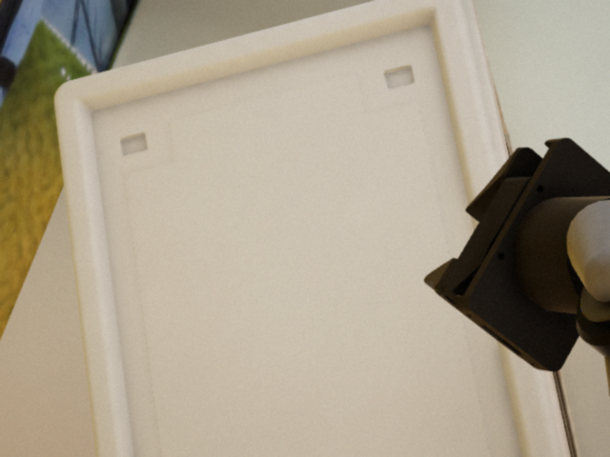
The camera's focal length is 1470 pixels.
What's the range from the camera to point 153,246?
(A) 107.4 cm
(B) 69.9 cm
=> A
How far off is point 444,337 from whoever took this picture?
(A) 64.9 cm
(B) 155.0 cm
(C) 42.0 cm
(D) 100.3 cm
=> D
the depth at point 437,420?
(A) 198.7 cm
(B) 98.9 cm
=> B
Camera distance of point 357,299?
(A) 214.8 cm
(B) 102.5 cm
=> B
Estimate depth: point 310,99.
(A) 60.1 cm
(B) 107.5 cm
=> B
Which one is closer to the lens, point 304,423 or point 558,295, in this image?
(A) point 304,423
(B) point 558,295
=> B
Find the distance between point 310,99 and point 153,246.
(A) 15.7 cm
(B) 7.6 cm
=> A
